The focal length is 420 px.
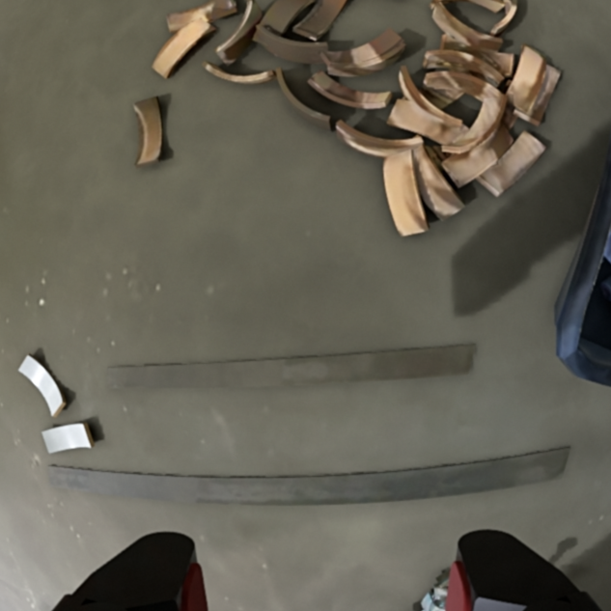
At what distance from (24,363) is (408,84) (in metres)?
0.42

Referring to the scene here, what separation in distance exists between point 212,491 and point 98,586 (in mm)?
241

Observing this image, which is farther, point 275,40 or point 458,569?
point 275,40

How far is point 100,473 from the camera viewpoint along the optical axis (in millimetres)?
354

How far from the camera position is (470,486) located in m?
0.31

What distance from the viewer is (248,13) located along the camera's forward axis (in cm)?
29.0

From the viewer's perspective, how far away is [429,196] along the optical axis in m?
0.29

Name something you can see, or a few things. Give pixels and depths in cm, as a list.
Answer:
- long flat metal strip (332, 484): 32.5 cm
- thin flat bar (383, 361): 31.5 cm

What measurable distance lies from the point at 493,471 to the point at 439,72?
0.32 meters

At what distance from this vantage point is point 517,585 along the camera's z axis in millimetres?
105

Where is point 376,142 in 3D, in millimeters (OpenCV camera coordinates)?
(50, -115, 281)

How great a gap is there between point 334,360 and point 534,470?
197 millimetres

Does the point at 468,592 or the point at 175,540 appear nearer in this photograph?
the point at 468,592

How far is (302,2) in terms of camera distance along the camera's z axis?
292mm

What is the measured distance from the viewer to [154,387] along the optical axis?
341 mm

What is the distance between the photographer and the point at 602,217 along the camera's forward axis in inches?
7.85

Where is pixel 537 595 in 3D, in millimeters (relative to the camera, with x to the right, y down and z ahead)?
(72, 92, 98)

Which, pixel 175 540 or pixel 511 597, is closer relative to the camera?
pixel 511 597
